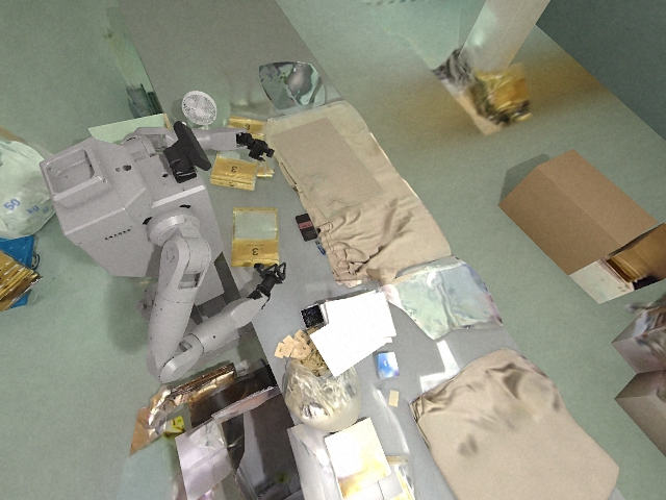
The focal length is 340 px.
**Question:** pixel [323, 211] vs the white paper card @ [359, 338], which is further away
**Answer:** Pixel [323, 211]

**Question:** The beige cloth @ [323, 152] is how far from the camera? Don't use digits.
**Answer:** Two hundred fifteen centimetres

**Question:** Is the distance from the camera to the gold bag @ [254, 227] smaller than the distance from the camera to pixel [159, 235]?
**Answer:** No

